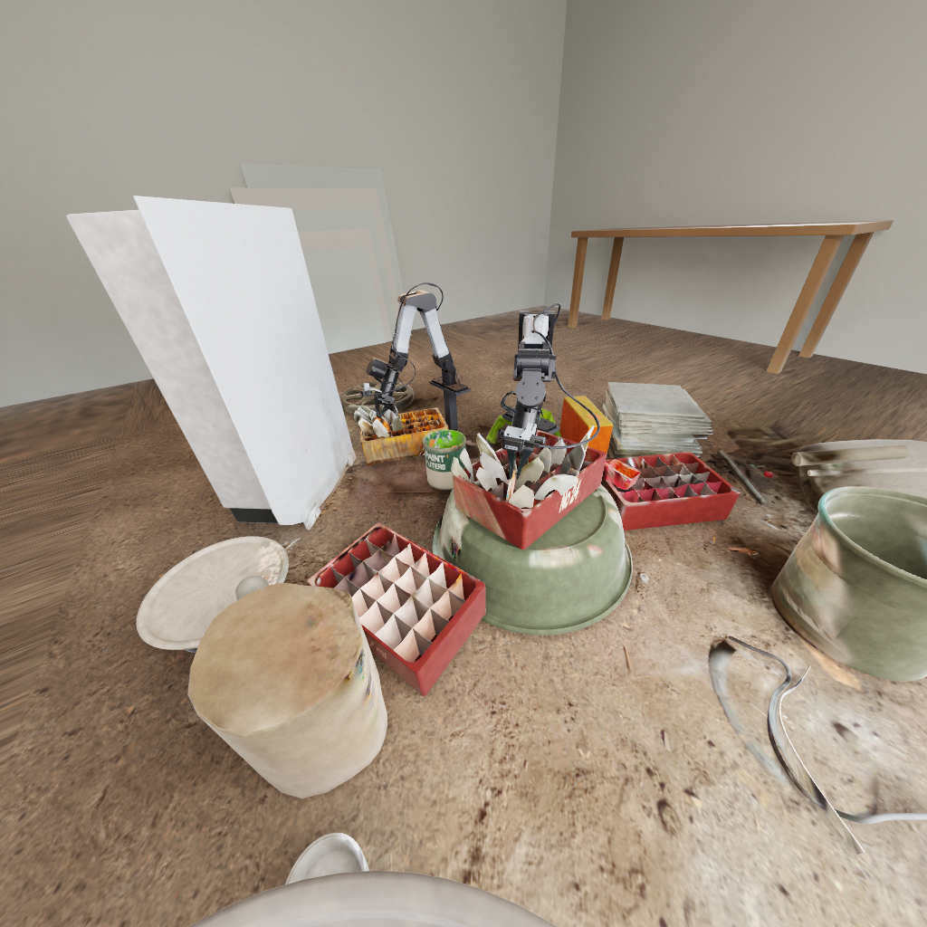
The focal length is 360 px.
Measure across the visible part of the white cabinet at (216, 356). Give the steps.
Real size: about 51.7 cm
Opposite edges: (159, 388), (315, 303)
Apparent size = sqrt((315 - 159)^2 + (388 - 303)^2) = 178 px
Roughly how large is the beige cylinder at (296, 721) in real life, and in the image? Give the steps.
Real size: about 37.0 cm
Opposite edges: (251, 593), (322, 793)
Apparent size = sqrt((322 - 251)^2 + (793 - 593)^2) = 212 px
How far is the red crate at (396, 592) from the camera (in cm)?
91.4
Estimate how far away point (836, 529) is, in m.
0.73
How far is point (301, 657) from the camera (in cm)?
56.5
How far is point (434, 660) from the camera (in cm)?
73.1
